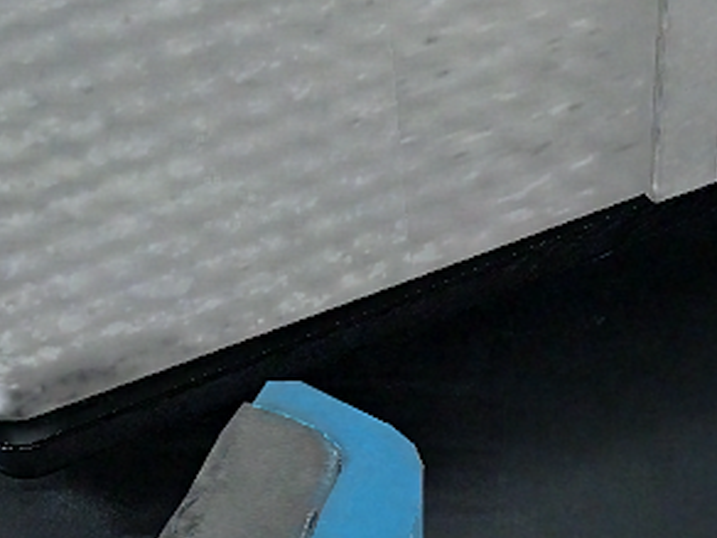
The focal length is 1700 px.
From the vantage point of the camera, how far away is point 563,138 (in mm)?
283

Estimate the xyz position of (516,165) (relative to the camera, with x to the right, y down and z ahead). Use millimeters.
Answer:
(27, -17, 283)

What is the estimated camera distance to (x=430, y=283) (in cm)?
31.8

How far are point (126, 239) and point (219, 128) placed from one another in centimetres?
2.3

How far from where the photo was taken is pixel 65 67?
9.26 inches

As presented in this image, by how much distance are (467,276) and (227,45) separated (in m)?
0.084

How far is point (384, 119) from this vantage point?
26.4 centimetres

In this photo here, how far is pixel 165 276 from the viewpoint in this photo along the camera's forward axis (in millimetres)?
269

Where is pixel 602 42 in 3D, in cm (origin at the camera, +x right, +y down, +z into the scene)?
(3.9, -3.6, 27.2)

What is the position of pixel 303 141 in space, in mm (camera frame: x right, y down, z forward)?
(-8, -20, 261)

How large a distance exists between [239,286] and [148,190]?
2.8cm

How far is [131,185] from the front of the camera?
0.832 feet

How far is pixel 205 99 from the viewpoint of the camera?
0.248 metres

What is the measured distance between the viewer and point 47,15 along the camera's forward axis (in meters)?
0.228

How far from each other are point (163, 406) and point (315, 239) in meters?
0.044

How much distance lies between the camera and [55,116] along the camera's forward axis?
0.788 ft
